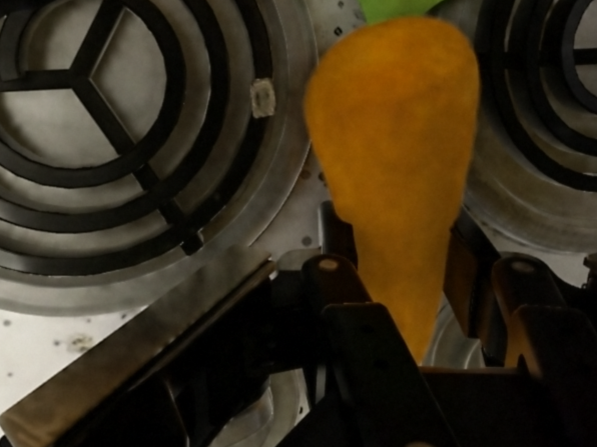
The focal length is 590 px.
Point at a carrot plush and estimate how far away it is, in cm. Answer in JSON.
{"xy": [373, 106], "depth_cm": 13.9}
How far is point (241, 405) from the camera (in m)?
0.119
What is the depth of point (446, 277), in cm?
15.9
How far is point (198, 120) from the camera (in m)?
0.168
